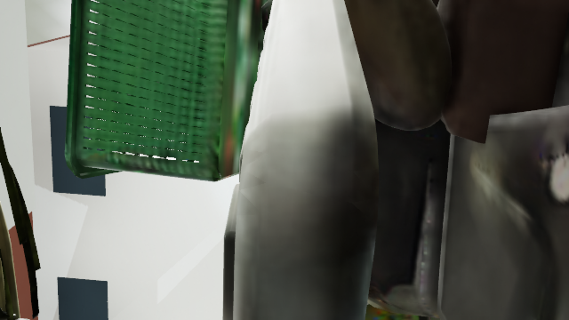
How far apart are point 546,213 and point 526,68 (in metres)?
0.078

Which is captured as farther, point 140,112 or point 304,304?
point 140,112

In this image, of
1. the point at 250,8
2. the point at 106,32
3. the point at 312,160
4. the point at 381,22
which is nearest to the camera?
the point at 312,160

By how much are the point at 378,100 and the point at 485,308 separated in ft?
0.412

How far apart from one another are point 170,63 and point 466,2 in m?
0.190

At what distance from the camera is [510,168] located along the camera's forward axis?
30.1cm

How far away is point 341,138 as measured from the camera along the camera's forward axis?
6.1cm

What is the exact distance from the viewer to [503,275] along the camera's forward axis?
31.2 centimetres

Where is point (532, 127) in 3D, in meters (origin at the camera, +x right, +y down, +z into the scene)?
(0.108, -0.014, 0.281)

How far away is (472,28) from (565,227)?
109 millimetres

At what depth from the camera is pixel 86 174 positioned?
0.432 m

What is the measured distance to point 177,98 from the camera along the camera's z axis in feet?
1.371

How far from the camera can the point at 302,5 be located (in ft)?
0.359

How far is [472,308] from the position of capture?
0.362m

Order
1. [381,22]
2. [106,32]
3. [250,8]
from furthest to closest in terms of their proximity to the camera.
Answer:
1. [250,8]
2. [106,32]
3. [381,22]

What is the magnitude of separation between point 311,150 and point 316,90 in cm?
1.3

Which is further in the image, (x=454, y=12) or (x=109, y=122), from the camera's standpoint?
(x=109, y=122)

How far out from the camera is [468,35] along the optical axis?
316mm

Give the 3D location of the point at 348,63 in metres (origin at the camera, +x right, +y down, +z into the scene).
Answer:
(0.008, -0.012, 0.079)

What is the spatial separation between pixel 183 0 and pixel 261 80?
0.347 meters

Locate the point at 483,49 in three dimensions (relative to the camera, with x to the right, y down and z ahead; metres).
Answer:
(0.097, -0.054, 0.316)

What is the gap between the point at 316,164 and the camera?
0.059 metres

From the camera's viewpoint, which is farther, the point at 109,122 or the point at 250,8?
the point at 250,8
